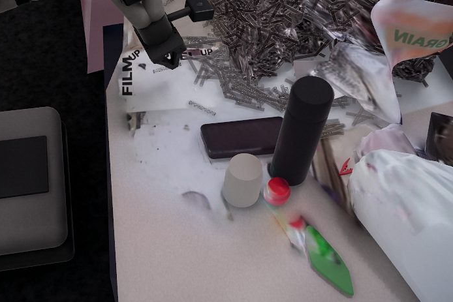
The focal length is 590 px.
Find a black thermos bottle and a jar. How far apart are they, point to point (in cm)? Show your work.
Black thermos bottle: at (289, 162), depth ≈ 97.2 cm
Jar: at (244, 190), depth ≈ 94.9 cm
Difference in the image plane ≈ 8.9 cm
Depth difference = 97.2 − 94.9 = 2.3 cm
Total distance = √(difference in the image plane² + depth difference²) = √(8.9² + 2.3²) = 9.2 cm
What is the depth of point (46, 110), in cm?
178.0
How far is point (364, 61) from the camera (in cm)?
113.4
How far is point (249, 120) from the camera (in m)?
1.086
